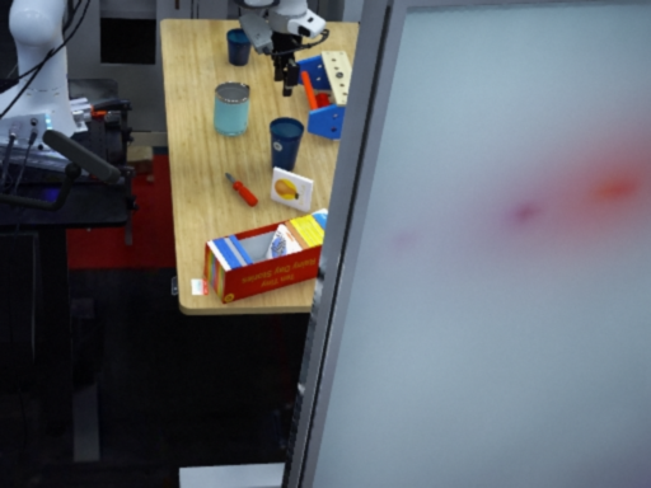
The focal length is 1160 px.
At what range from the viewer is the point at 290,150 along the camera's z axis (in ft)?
9.33

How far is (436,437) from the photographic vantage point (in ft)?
6.99

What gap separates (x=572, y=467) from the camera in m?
2.34

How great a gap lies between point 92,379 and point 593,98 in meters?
2.09

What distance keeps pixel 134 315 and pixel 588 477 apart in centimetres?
167.0

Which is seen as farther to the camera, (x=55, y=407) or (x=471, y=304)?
(x=55, y=407)

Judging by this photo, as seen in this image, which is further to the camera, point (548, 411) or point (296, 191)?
point (296, 191)

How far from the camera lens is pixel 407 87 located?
5.133ft

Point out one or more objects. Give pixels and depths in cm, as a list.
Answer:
- red screwdriver [251,200]: 276.7 cm
- teal mug [232,97]: 300.5 cm
- small white book [298,191]: 276.0 cm
- dark blue cup [279,127]: 288.2 cm

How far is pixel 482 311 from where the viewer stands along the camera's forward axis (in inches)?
75.93

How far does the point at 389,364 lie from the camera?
1.95 meters

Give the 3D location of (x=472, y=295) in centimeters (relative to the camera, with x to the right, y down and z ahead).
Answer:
(24.0, 8.4, 189.3)

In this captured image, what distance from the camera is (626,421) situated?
2286mm

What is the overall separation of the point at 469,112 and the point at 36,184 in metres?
1.41

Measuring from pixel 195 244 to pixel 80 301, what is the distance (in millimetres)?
1068

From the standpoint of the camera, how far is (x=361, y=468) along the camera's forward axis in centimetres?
212.4

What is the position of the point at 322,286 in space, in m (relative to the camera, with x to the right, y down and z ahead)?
(-0.005, 0.065, 1.761)

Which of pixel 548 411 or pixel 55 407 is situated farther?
pixel 55 407
